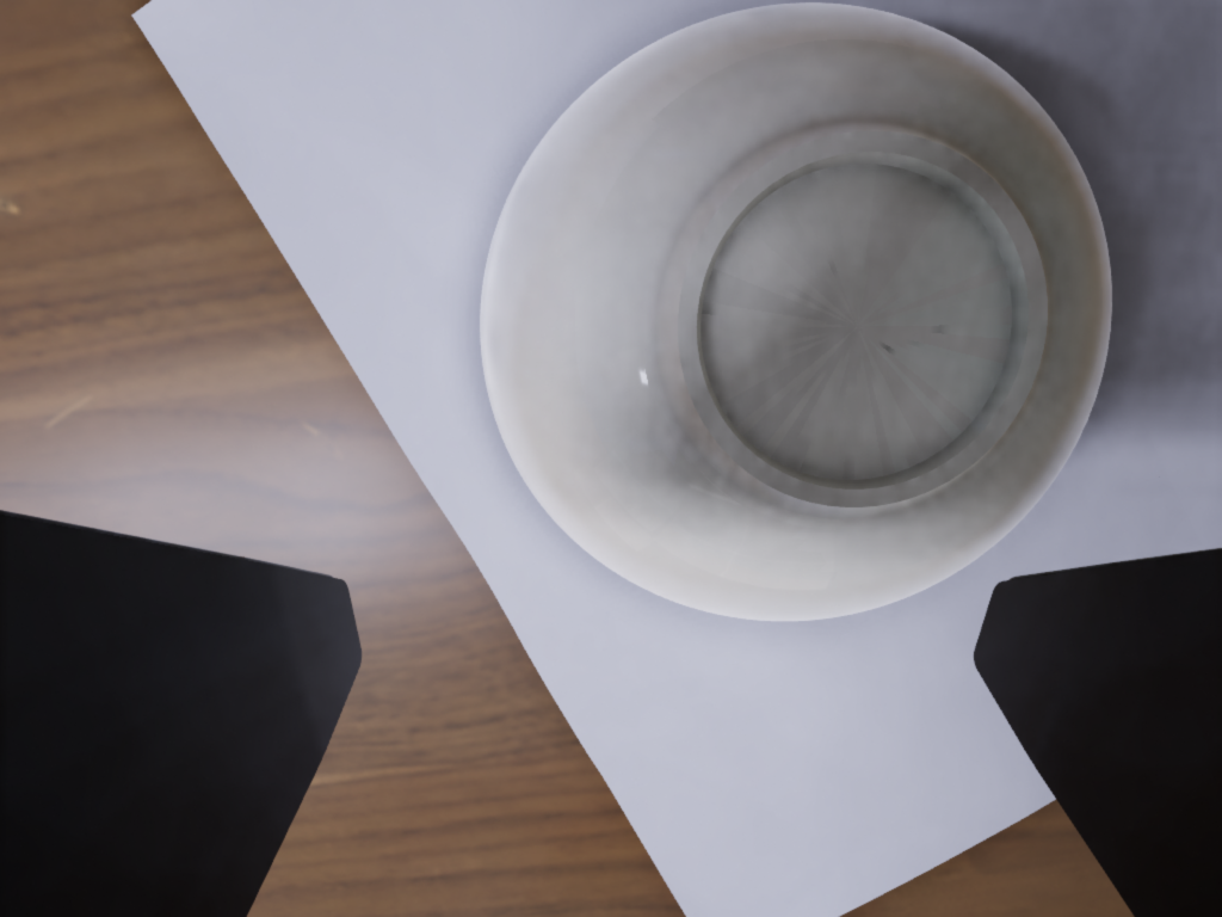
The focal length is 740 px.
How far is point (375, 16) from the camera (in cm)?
16.9
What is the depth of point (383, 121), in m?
0.172
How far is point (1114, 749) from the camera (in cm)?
6.2
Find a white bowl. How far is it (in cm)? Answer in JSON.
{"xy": [777, 349], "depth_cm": 11.9}
